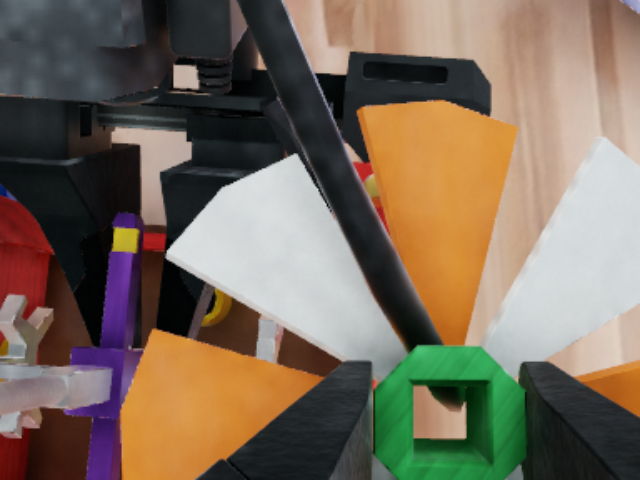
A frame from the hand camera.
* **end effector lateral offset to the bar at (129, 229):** 7.4 cm left
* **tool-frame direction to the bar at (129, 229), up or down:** Down
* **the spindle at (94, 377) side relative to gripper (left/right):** Left
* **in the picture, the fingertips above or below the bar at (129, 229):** Below
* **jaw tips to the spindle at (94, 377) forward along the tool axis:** 7.2 cm
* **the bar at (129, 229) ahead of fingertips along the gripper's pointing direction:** 10.9 cm
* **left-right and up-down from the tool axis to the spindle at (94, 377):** 7.3 cm left / 3.6 cm down
